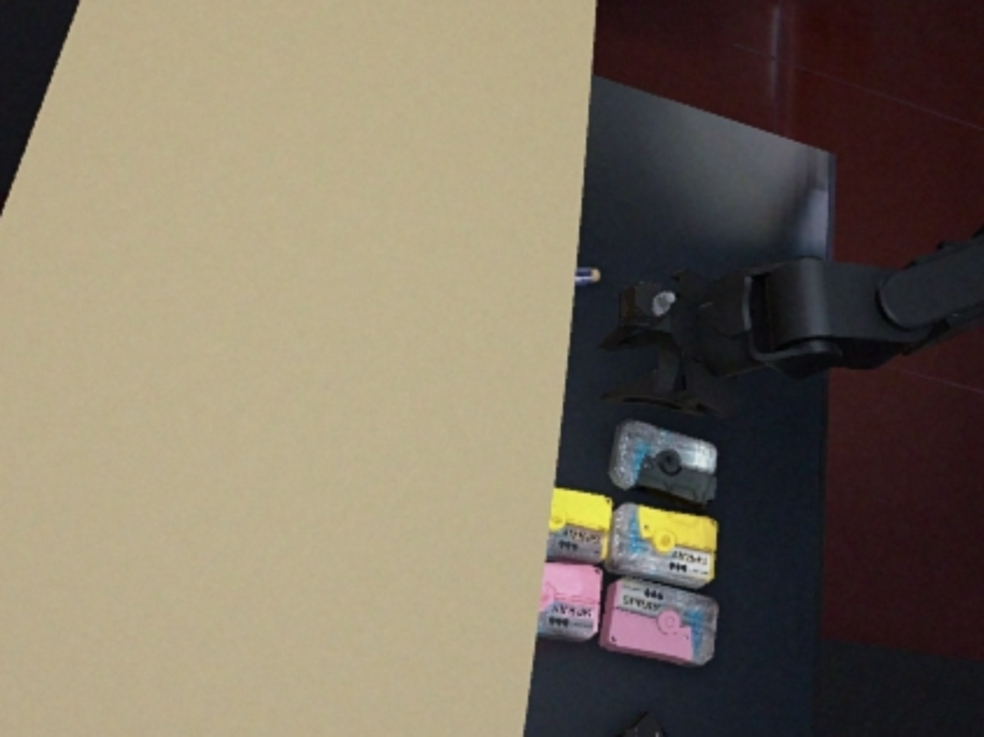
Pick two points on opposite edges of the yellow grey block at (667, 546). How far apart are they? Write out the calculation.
True size ≈ 9.4 cm
Opposite edges: (607, 534), (713, 555)
Apparent size = √((713 - 607)² + (555 - 534)²) = 108 px
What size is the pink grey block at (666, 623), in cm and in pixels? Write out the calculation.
True size ≈ 9.3 cm
Opposite edges: (604, 610), (713, 633)
Apparent size = √((713 - 604)² + (633 - 610)²) = 111 px
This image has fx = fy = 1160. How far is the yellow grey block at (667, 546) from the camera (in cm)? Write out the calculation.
Distance from the camera = focal length · true size / apparent size = 1160 · 9.4 / 108 = 101.0 cm
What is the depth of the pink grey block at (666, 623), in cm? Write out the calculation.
Distance from the camera = focal length · true size / apparent size = 1160 · 9.3 / 111 = 97.2 cm
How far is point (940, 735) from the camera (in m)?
1.572
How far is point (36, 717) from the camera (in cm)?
35.9
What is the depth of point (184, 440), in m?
0.404
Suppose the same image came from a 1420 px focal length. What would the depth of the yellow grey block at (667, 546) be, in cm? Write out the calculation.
Distance from the camera = focal length · true size / apparent size = 1420 · 9.4 / 108 = 123.6 cm
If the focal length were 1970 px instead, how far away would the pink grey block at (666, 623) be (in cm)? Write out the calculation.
Distance from the camera = focal length · true size / apparent size = 1970 · 9.3 / 111 = 165.1 cm
